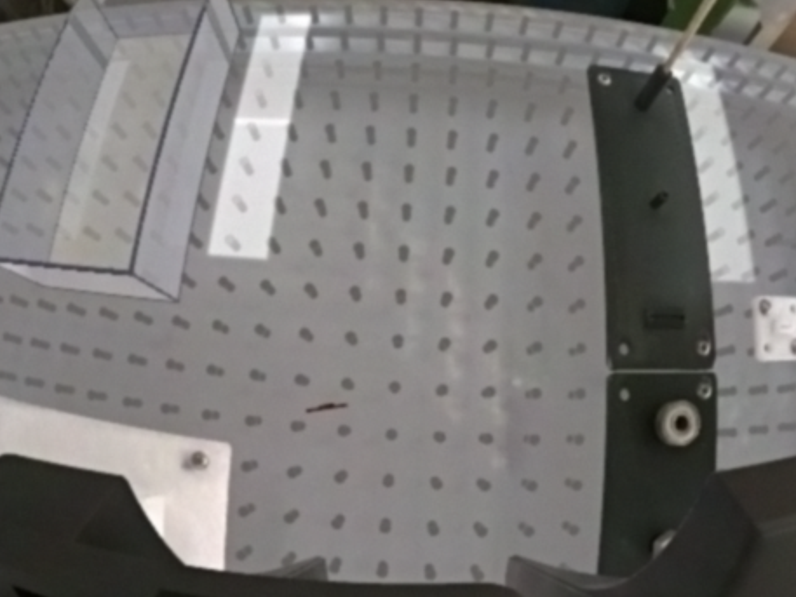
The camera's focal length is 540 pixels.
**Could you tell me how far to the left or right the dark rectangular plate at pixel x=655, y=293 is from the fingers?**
13.7 centimeters to the right.

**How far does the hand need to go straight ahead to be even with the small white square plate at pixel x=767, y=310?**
15.4 centimeters.

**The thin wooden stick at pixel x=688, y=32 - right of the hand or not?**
Yep.

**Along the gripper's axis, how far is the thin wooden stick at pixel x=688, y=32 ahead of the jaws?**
16.6 centimeters.

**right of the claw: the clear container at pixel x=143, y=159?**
Nope.

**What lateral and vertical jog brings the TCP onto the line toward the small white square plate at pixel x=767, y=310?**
21.5 centimeters to the right and 1.4 centimeters up.

